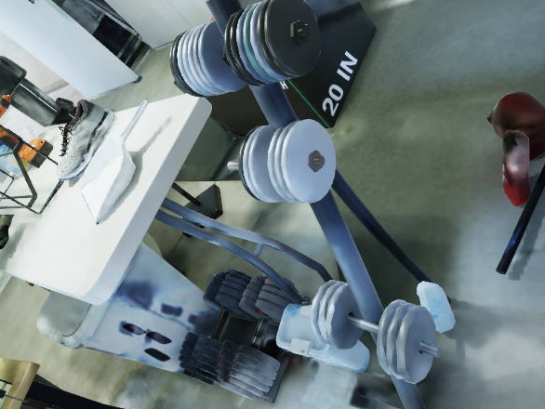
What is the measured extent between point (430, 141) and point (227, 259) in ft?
3.386

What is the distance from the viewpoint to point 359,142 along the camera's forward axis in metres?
2.079

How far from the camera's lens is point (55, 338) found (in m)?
1.588

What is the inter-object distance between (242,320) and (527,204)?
1.121 m

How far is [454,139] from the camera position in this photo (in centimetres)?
176.9

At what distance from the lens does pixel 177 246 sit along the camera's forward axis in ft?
8.326

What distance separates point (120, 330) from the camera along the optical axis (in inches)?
64.28

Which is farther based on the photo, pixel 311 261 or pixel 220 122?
pixel 220 122

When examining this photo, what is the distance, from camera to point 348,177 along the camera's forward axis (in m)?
2.006

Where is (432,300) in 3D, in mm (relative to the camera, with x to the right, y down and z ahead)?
(427, 258, 1274)

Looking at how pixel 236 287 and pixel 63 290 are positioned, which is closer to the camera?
pixel 63 290

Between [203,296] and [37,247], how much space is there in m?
0.665

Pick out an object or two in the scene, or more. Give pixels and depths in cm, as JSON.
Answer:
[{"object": "black glove", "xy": [0, 240], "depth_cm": 147.9}, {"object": "white dustpan", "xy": [115, 157], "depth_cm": 138.0}, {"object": "black wire rack", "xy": [16, 153], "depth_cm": 147.9}]

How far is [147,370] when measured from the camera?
2.146 meters

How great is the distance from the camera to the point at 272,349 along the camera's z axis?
1.752 metres

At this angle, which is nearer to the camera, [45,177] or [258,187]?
[258,187]

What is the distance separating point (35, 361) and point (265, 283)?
189.9 cm

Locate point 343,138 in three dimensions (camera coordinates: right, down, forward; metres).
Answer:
(0.321, -0.296, 2.157)
